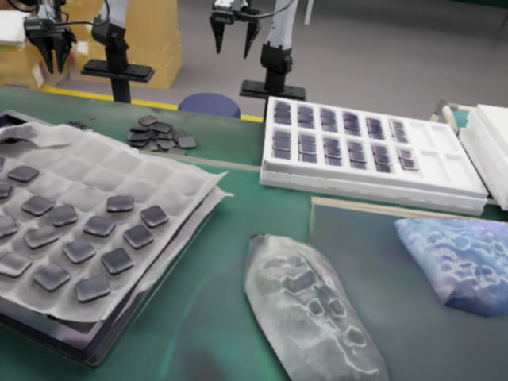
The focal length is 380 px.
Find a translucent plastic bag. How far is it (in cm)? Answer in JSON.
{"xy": [294, 313], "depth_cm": 58.0}
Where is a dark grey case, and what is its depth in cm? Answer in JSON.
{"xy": [86, 251], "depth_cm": 61.1}
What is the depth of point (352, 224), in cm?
80.6
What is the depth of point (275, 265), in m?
0.66
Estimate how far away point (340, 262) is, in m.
0.72
